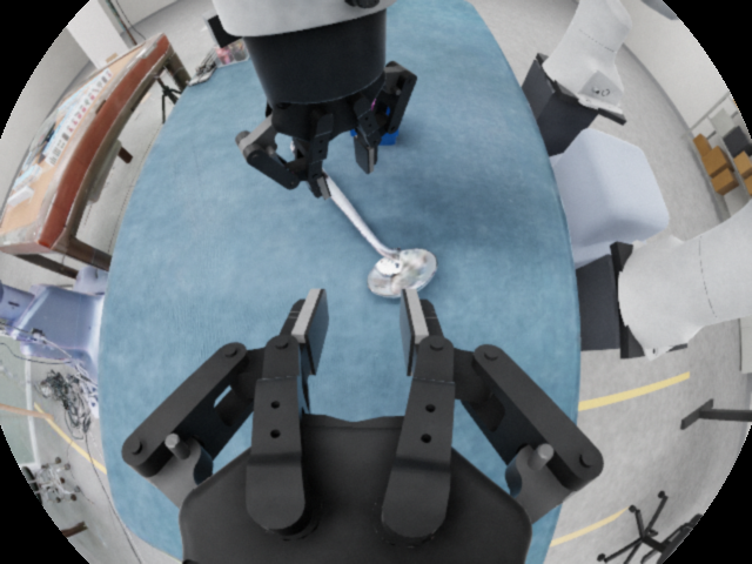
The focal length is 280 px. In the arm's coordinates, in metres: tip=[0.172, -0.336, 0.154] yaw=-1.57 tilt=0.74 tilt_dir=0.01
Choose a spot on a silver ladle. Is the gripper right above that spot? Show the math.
Silver ladle: at (383, 283)
Going straight down, the gripper lands at: (371, 332)
Offset right in the picture: about 0.013 m
Offset up in the picture: about 0.051 m
Picture right, in the arm's axes = (cos(yaw), sin(yaw)) = (cos(-1.57), sin(-1.57)) = (0.001, -1.000)
Picture up, in the arm's axes = (-sin(yaw), cos(yaw)) = (1.000, 0.001)
Move = offset right * picture right + offset up * picture up = 0.013 * (0.001, -1.000) + 0.051 * (1.000, 0.001) = (0.051, -0.013) m
New position = tip + move = (0.172, -0.336) + (0.051, -0.013) = (0.223, -0.349) m
Length of the move = sqrt(0.051^2 + (-0.013)^2) = 0.053 m
Lined up (within 0.02 m)? 0.053 >= 0.02, so no
